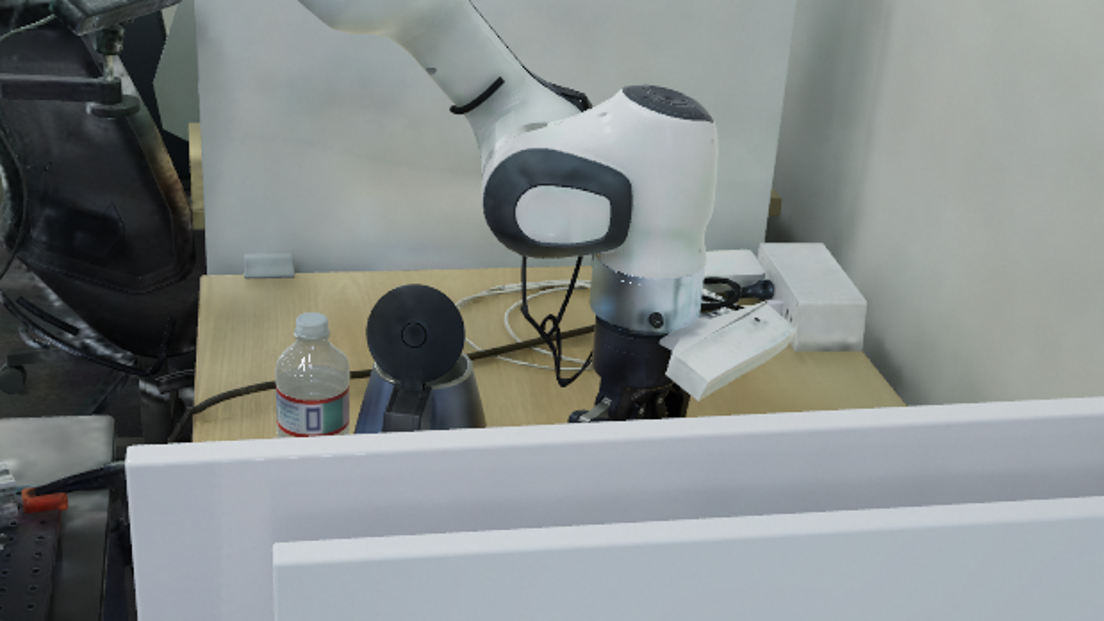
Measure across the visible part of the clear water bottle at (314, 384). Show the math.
Physical span ~ 6.1 cm
Edges: (276, 386), (349, 384)
Span in pixels = sqrt((349 - 276)**2 + (386 - 384)**2) = 73 px
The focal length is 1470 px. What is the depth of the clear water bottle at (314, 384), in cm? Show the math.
Distance = focal length * physical span / span in pixels = 1470 * 6.1 / 73 = 122.8 cm
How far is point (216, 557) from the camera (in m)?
0.493
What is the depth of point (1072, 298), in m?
1.397
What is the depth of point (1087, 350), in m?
1.376
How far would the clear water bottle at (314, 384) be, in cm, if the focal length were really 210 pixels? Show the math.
Distance = focal length * physical span / span in pixels = 210 * 6.1 / 73 = 17.5 cm
